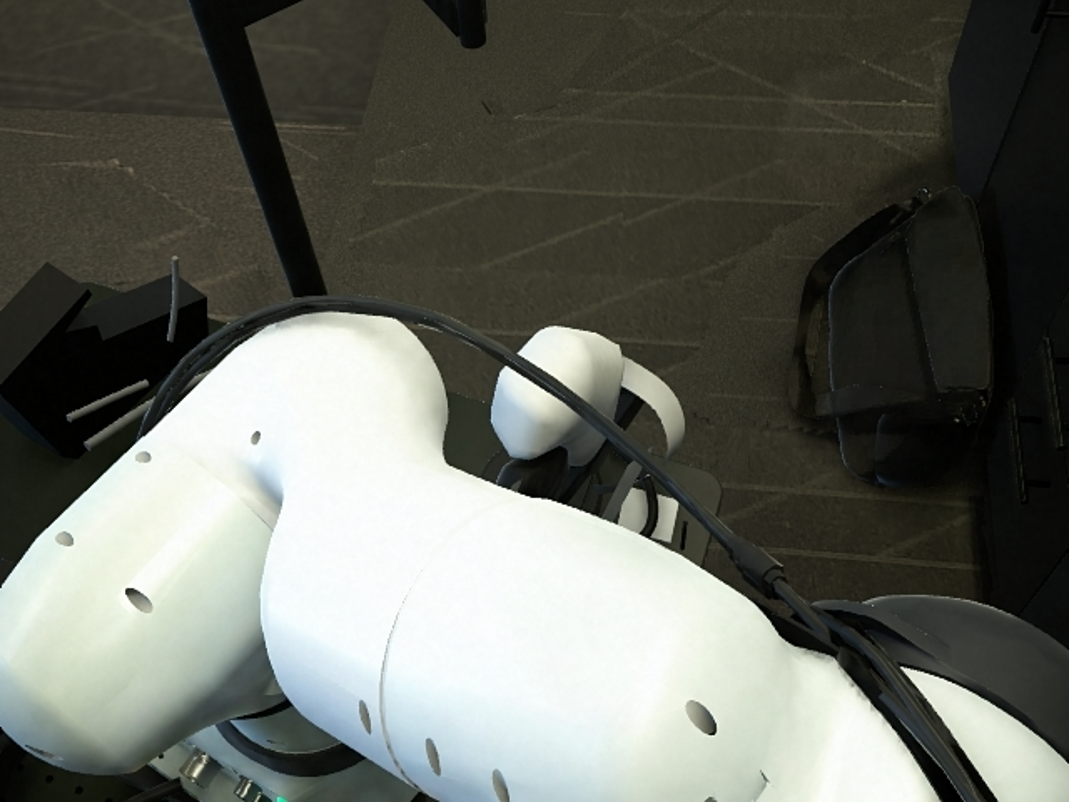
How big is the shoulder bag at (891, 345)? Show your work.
Physical size: about 46.8 cm
Opposite edges: (891, 205), (891, 486)
Apparent size = 486 - 205 = 281 px
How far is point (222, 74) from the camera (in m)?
0.76
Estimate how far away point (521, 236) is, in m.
2.22
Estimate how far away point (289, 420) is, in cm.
49.5
